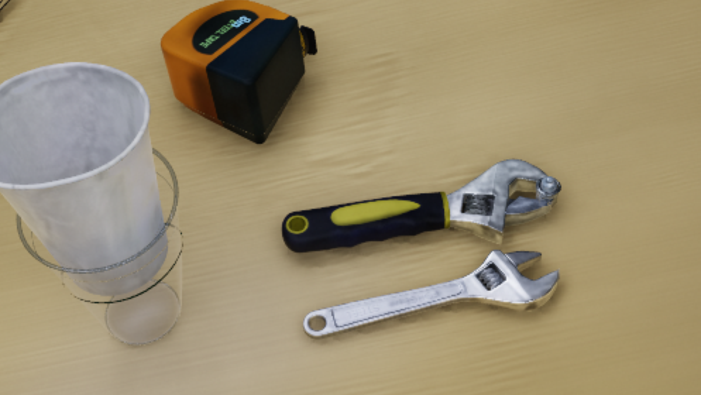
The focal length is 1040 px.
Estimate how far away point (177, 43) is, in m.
0.699
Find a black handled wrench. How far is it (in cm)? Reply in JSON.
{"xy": [313, 225], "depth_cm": 63.9}
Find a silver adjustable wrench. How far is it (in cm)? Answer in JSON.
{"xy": [501, 280], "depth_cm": 61.0}
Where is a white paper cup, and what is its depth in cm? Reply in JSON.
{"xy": [69, 127], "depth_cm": 55.8}
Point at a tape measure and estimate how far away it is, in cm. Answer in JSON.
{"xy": [244, 67], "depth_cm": 67.0}
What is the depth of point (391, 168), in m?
0.677
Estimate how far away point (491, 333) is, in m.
0.600
